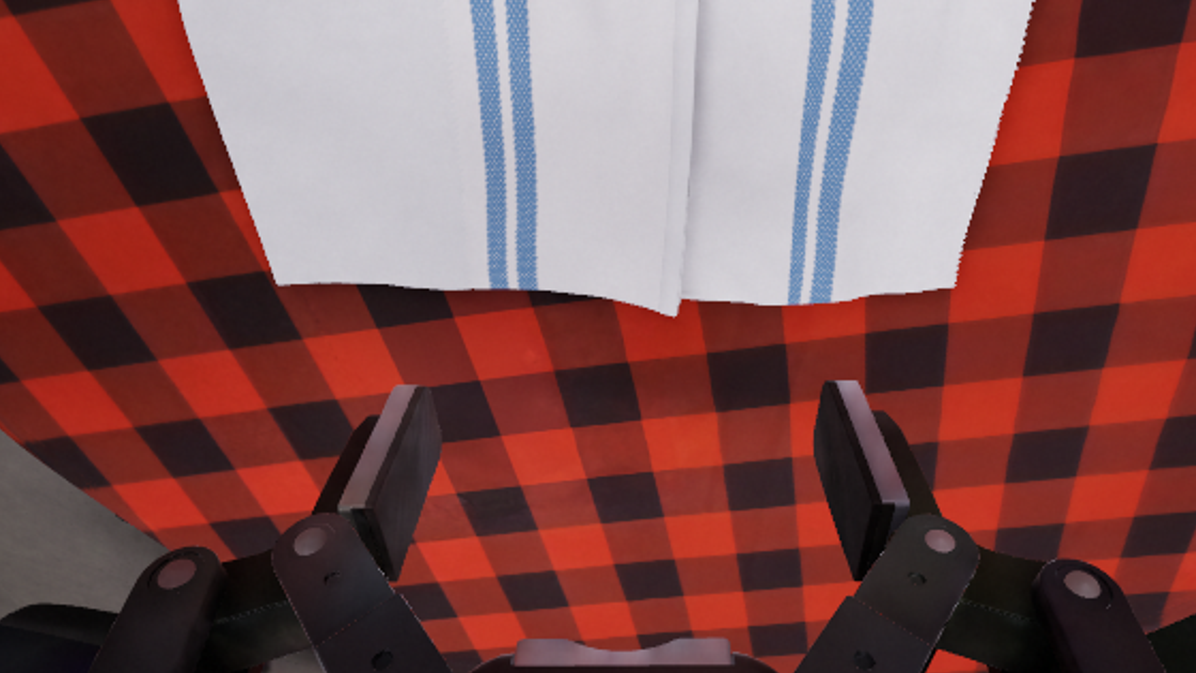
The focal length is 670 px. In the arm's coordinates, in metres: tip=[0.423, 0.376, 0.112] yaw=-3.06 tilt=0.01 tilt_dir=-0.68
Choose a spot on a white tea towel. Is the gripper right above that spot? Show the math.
White tea towel: at (520, 167)
Where the gripper would land: (632, 179)
Gap right in the picture ~ -0.046 m
Gap up in the picture ~ 0.002 m
Picture right, in the arm's axes = (cos(yaw), sin(yaw)) = (cos(-3.06), sin(-3.06)) = (-0.997, -0.082)
Picture up, in the arm's axes = (-sin(yaw), cos(yaw)) = (0.082, -0.997)
Move = gap right * picture right + gap up * picture up = -0.046 * (-0.997, -0.082) + 0.002 * (0.082, -0.997) = (0.046, 0.002) m
New position = tip + move = (0.423, 0.376) + (0.046, 0.002) = (0.469, 0.378) m
Distance to move = sqrt(0.046**2 + 0.002**2) = 0.046 m
Lined up (within 0.02 m)? 0.046 >= 0.02, so no
